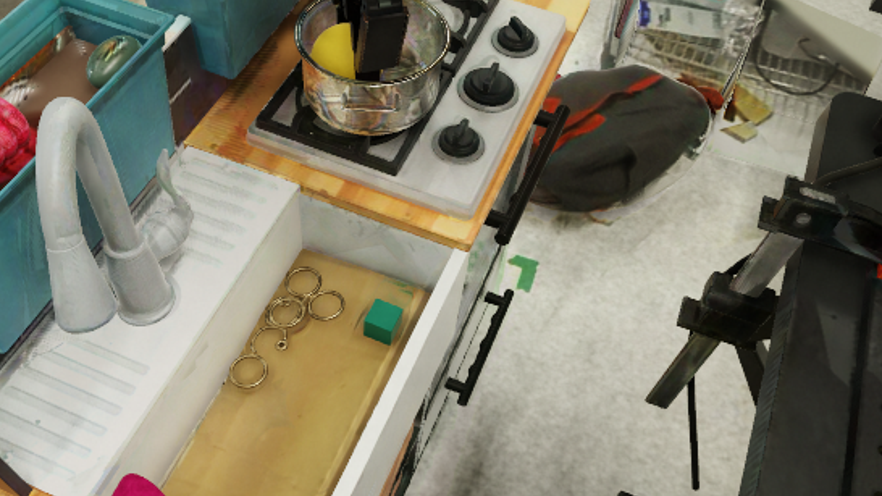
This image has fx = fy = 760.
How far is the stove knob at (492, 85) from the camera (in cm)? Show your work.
True size: about 4.5 cm
Opposite edges: (466, 95), (510, 79)
Apparent size = sqrt((510 - 466)^2 + (95 - 79)^2) = 47 px
Depth = focal length * true size / apparent size = 760 * 4.5 / 47 = 72.8 cm
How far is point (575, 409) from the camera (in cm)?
121.2
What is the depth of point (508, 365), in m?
1.248
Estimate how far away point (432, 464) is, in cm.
115.3
